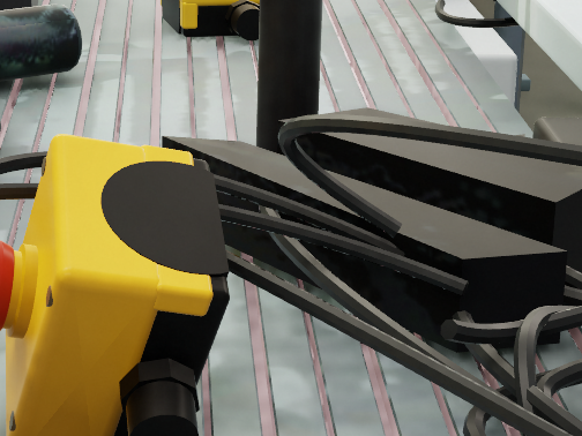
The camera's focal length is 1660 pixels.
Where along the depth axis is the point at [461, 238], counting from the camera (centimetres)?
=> 60.4 centimeters
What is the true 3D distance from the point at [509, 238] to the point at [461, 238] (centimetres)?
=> 1.8 centimeters
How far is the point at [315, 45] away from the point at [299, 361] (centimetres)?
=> 16.9 centimeters
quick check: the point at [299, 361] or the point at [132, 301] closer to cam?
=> The point at [132, 301]
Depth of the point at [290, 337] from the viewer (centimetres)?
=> 61.6 centimeters
